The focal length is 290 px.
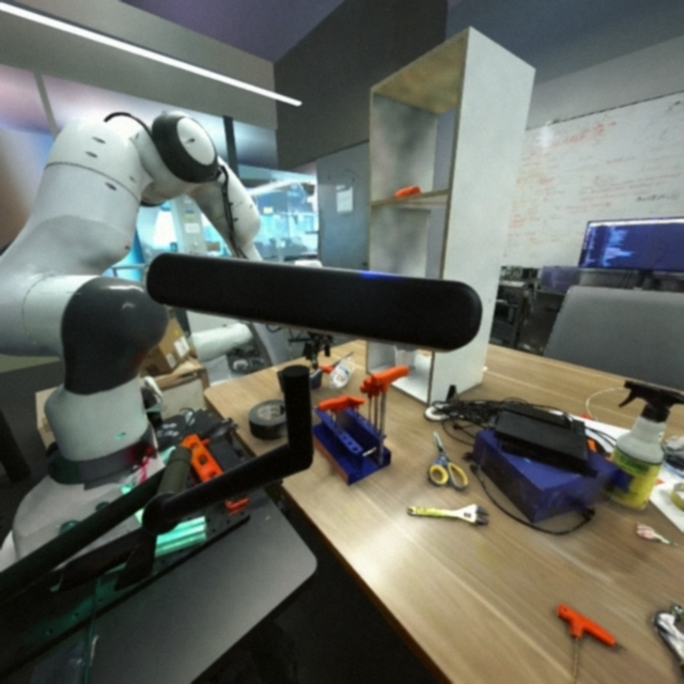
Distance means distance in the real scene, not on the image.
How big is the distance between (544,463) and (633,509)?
0.19 m

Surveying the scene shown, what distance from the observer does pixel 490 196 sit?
30.81 inches

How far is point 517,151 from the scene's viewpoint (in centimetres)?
79.9

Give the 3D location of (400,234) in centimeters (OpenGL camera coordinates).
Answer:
(20.8, 38.4, -103.0)

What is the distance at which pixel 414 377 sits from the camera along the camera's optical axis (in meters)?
1.06

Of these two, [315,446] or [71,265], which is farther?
[315,446]

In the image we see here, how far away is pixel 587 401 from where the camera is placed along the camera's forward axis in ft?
3.00

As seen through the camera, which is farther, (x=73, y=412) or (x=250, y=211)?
(x=250, y=211)

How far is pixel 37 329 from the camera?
34.2 cm

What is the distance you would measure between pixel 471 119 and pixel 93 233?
784 mm

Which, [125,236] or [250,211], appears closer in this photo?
[125,236]

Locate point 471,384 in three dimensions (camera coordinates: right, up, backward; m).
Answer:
(0.459, -0.149, -1.019)

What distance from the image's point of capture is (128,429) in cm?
43.4

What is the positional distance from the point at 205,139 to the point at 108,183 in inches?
6.98

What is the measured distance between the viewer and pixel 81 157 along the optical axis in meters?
0.39

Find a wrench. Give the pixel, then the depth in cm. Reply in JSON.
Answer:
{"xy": [467, 512], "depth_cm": 55.0}

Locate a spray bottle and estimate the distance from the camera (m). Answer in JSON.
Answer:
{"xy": [634, 459], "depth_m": 0.537}

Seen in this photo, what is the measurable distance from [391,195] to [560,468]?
876 mm

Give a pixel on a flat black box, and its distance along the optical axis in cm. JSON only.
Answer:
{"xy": [559, 431], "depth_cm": 60.1}

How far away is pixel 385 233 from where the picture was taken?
989mm

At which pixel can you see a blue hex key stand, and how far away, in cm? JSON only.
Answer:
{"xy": [359, 451], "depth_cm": 60.9}
